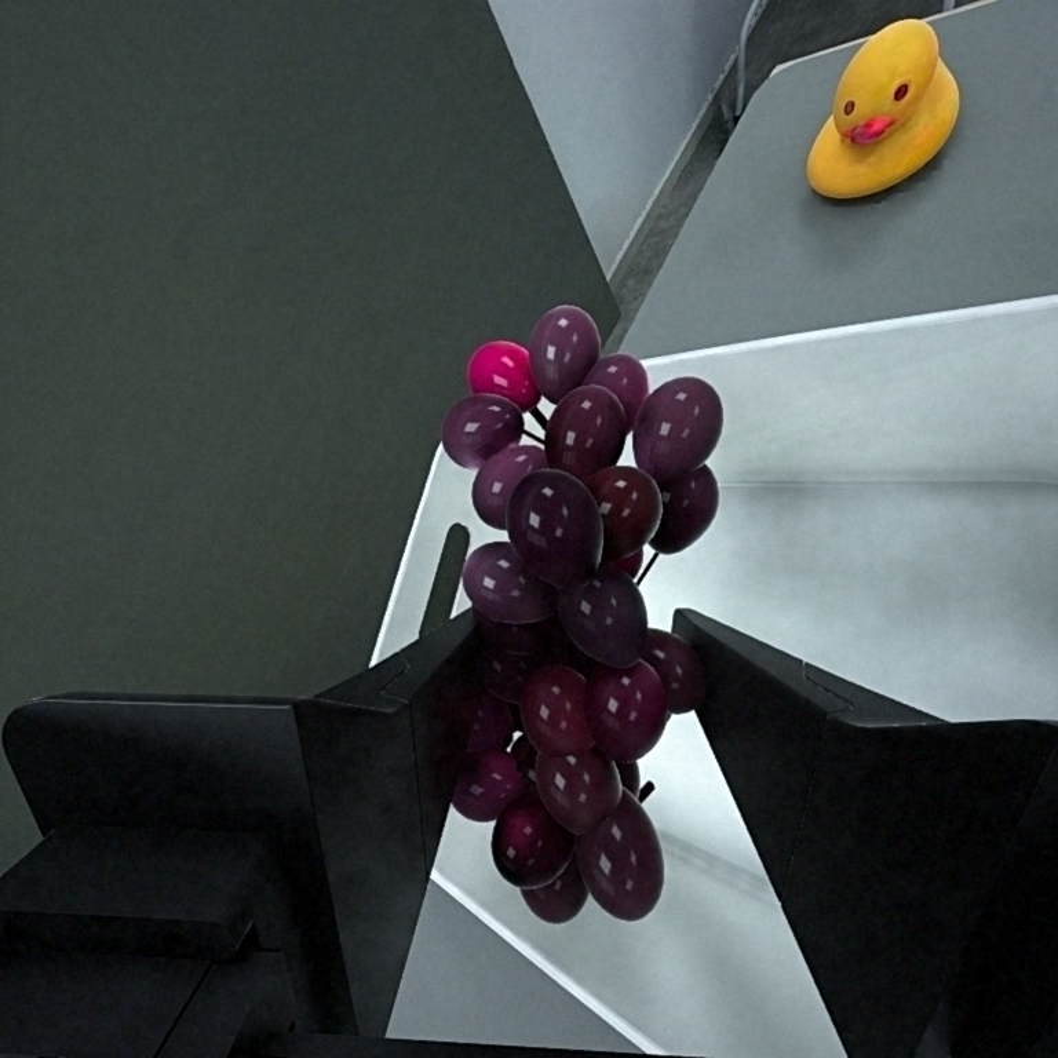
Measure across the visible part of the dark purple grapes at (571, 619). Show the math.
Physical size: about 13.1 cm
Opposite edges: (555, 924), (588, 314)
Apparent size = sqrt((588 - 555)^2 + (924 - 314)^2) = 611 px
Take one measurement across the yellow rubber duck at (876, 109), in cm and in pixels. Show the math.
Physical size: about 6.3 cm
Opposite edges: (836, 92), (946, 139)
Apparent size = sqrt((946 - 836)^2 + (139 - 92)^2) = 120 px
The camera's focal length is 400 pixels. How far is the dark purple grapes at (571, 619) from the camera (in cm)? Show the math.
Distance from the camera = focal length * physical size / apparent size = 400 * 13.1 / 611 = 8.6 cm
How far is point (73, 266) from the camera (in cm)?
51.5
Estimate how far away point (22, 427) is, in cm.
53.4
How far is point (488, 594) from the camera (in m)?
0.078
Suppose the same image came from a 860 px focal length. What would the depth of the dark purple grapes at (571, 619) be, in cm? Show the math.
Distance from the camera = focal length * physical size / apparent size = 860 * 13.1 / 611 = 18.4 cm
